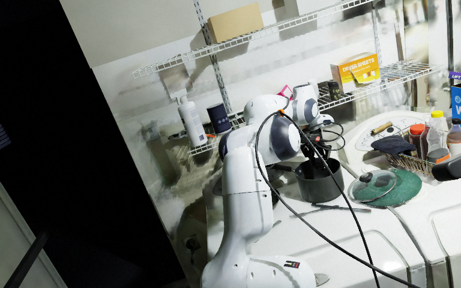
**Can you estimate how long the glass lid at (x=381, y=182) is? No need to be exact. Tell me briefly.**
close to 19 cm

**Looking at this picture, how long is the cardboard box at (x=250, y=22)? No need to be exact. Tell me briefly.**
It comes to about 24 cm.

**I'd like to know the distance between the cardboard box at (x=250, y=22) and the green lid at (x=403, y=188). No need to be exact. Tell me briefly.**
roughly 91 cm

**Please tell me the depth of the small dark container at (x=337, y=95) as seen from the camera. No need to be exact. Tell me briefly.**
About 137 cm.

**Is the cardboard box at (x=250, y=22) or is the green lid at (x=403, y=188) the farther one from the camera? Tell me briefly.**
The cardboard box sits farther back.

